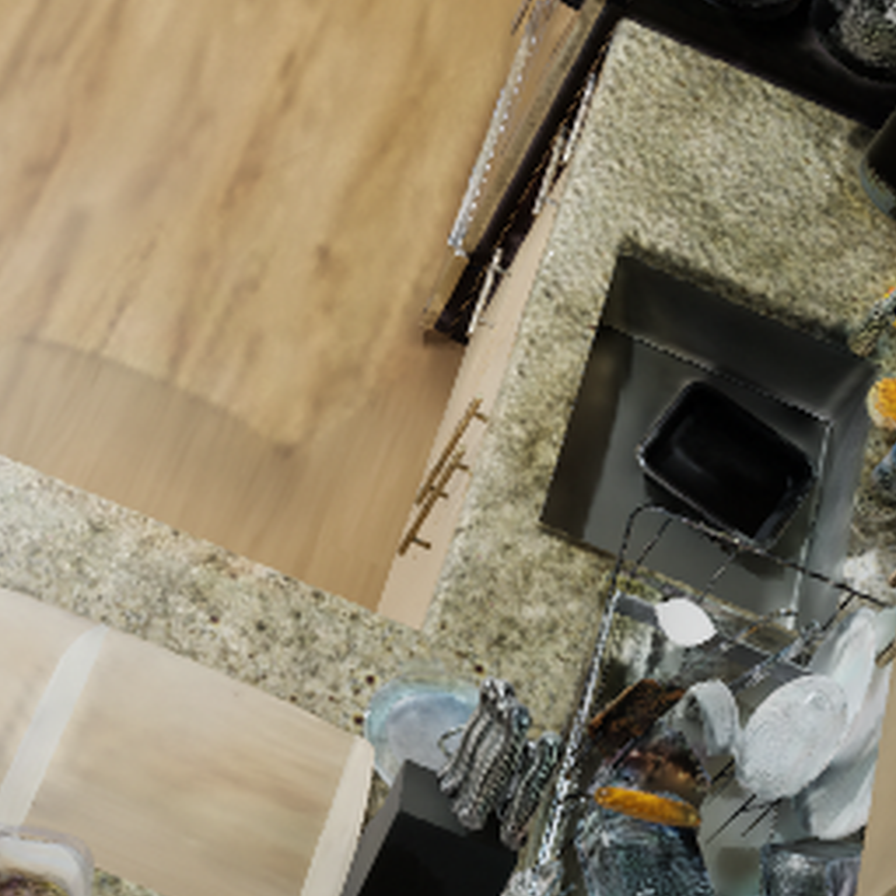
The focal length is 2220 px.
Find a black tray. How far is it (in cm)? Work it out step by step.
Location: (715, 467)
Endpoints: (660, 420), (794, 516)
Size in pixels = sqrt((794 - 660)**2 + (516 - 420)**2) = 165 px
Real size ~ 21.4 cm
Distance from the camera = focal length * real size / size in pixels = 2220 * 21.4 / 165 = 287.9 cm
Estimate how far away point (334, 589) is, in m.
3.52
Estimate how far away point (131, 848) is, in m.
2.24
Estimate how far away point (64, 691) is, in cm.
231.2
